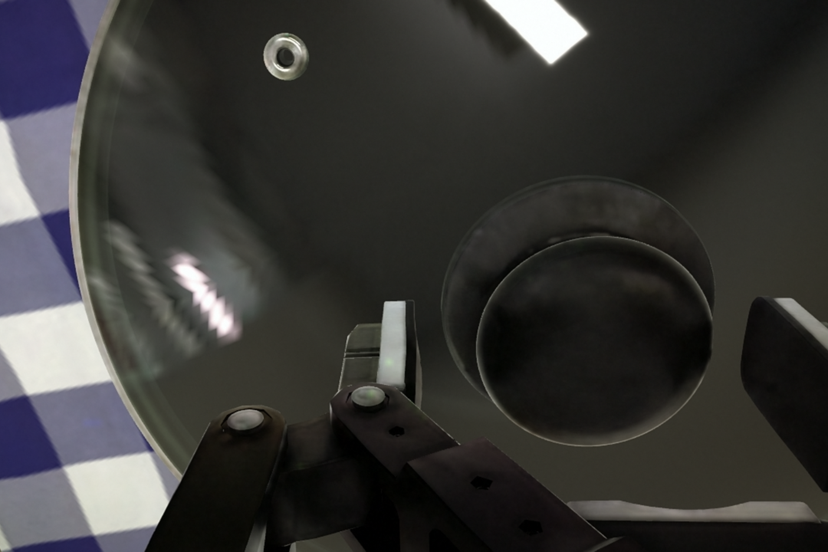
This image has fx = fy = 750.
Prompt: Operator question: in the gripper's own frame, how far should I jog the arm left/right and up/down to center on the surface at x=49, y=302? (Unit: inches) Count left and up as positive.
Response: (+7.5, -2.5)

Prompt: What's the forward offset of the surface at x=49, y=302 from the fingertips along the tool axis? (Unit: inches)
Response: 5.3

